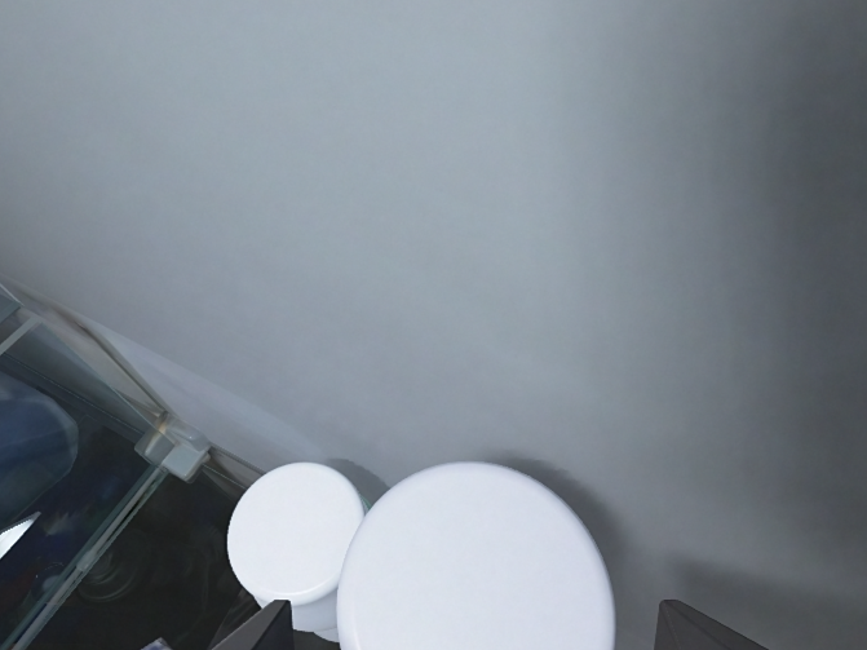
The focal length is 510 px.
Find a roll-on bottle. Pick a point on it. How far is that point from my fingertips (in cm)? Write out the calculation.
Where the fingertips would meet: pixel (474, 630), depth ~ 8.8 cm
Roll-on bottle: pixel (513, 602), depth ~ 8.2 cm
Forward = object depth - fingertip depth = 8.2 - 8.8 = -0.6 cm
Right of the fingertips ~ 0.6 cm
Down from the fingertips ~ -0.8 cm
Distance = sqrt(forward**2 + right**2 + down**2) = sqrt((-0.6)**2 + 0.6**2 + (-0.8)**2) = 1.2 cm
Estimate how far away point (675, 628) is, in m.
0.081
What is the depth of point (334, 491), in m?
0.176
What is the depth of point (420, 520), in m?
0.089
